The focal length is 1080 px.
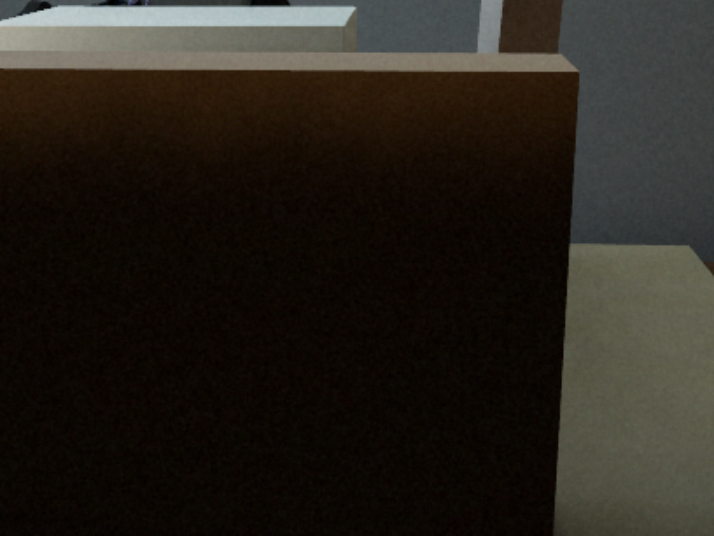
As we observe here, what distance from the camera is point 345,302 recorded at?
0.865 meters

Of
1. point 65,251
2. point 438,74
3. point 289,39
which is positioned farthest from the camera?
point 289,39

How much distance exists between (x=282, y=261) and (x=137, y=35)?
1.033ft

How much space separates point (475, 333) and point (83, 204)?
0.327 m

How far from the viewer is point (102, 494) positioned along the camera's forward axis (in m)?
0.932

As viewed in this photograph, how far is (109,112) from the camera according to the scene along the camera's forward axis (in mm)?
828

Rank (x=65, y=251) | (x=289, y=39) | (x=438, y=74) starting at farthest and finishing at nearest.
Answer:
1. (x=289, y=39)
2. (x=65, y=251)
3. (x=438, y=74)

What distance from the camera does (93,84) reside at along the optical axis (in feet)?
2.695

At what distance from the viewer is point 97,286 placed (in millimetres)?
873

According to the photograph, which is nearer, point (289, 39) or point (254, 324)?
point (254, 324)

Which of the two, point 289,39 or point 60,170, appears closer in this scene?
point 60,170

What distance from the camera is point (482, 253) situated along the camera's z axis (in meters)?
0.846

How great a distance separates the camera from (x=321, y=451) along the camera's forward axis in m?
0.908

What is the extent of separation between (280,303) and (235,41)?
0.982ft

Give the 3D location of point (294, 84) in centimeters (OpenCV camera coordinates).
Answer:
(-4.7, -13.8, 81.3)

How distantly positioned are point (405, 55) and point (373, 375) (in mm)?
266

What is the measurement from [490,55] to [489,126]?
106 mm

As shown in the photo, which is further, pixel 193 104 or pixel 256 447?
pixel 256 447

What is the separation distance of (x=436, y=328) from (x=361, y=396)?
0.086 metres

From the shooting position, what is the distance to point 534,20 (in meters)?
1.541

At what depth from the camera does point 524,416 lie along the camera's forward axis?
2.914 feet

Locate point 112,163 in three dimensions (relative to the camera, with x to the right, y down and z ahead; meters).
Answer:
(-0.190, -0.081, 0.840)

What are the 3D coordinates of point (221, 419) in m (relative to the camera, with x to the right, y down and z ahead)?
(-0.113, 0.126, 0.904)
